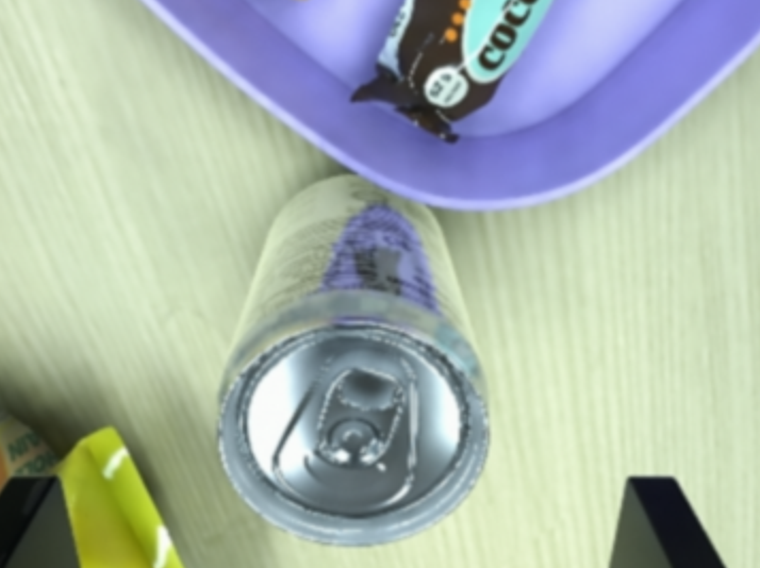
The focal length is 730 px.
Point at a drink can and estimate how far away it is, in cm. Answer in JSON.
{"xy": [365, 296], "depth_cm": 14.0}
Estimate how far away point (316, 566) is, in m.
0.297
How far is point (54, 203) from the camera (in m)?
0.231
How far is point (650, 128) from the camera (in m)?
0.192
